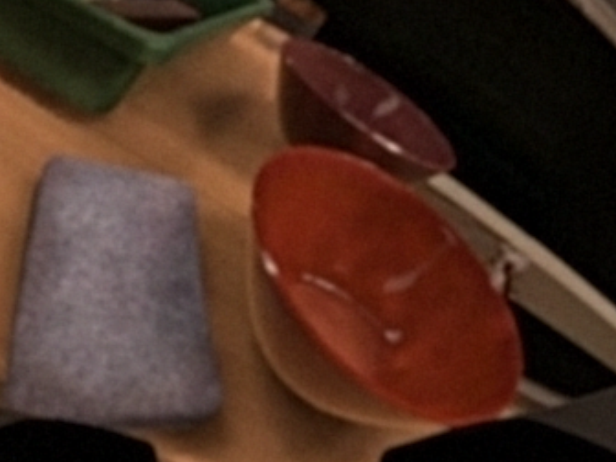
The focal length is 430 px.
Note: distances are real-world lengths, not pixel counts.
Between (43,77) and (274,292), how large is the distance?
0.194 m

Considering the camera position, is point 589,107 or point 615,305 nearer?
point 589,107

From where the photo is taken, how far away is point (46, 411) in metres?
0.098

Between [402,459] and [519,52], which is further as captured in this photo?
[519,52]

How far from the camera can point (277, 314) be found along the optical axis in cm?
13.2

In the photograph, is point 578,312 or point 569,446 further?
point 578,312

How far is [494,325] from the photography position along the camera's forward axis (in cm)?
20.0

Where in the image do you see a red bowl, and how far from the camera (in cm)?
(395, 274), 23.8 cm

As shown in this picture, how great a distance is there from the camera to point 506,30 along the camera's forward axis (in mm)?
659

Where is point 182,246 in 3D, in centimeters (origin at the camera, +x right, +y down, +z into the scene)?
(-5.1, 0.7, 17.2)

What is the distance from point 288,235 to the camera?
21.1 cm

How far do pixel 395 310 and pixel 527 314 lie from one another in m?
0.948

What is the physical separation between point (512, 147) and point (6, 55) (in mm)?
828

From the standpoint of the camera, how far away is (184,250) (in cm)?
17.1

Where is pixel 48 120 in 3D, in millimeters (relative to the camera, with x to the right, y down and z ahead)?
(-141, -58, 200)

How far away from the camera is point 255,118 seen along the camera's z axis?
337mm

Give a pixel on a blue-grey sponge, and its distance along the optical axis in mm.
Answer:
(132, 270), 149 mm

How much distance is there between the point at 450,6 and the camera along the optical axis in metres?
0.654

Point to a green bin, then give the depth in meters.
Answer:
(103, 76), 0.205 meters

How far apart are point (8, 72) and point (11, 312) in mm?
164
